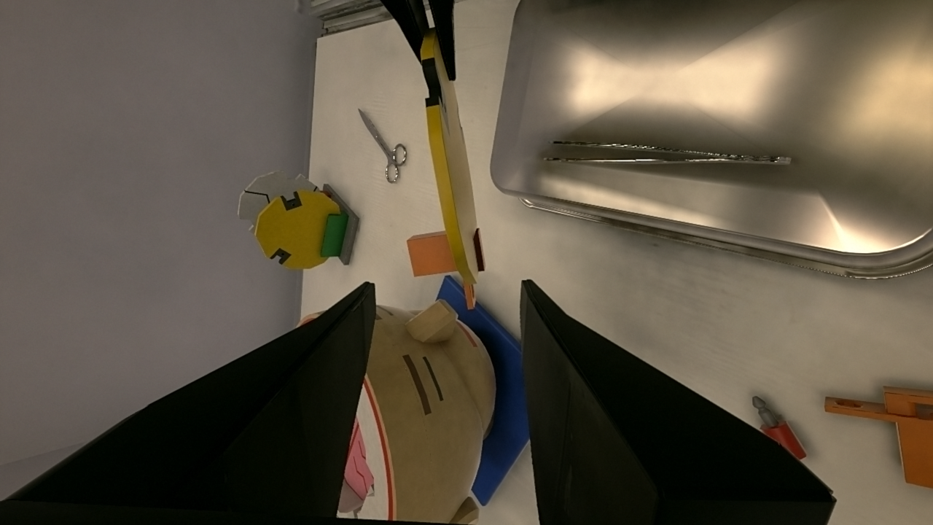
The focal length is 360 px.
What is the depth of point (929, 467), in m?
0.15
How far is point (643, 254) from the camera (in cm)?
23.9
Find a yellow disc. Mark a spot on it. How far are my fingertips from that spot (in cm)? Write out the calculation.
Where the fingertips would meet: at (448, 325), depth ≈ 12.1 cm
Yellow disc: at (305, 233), depth ≈ 50.3 cm
Forward = object depth - fingertip depth = 50.3 - 12.1 = 38.2 cm
Right of the fingertips ≈ -21.9 cm
Down from the fingertips ≈ -6.1 cm
Total distance = √(forward² + right² + down²) = √(38.2² + (-21.9)² + (-6.1)²) = 44.5 cm
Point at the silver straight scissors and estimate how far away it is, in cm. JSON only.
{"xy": [374, 130], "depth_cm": 46.9}
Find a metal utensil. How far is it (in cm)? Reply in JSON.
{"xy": [777, 160], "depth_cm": 14.8}
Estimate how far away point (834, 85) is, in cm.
14.0
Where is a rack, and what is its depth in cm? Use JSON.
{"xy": [343, 223], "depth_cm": 52.4}
